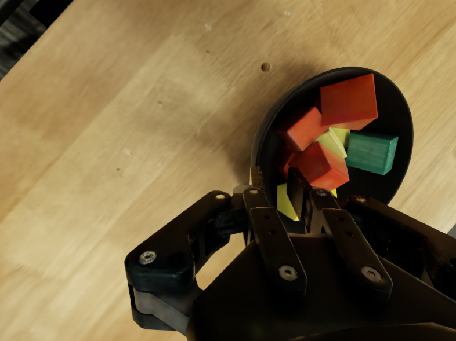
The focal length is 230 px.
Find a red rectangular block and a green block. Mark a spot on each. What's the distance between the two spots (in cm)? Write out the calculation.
Red rectangular block: pixel (304, 125), depth ~ 21.7 cm
Green block: pixel (368, 151), depth ~ 23.7 cm
Gap across the image ~ 7.8 cm
Depth gap = 23.7 - 21.7 = 2.0 cm
Total distance = sqrt(gap across the image**2 + depth gap**2) = sqrt(7.8**2 + 2.0**2) = 8.1 cm
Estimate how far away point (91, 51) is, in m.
0.191
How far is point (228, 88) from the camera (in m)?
0.231
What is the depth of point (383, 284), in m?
0.065
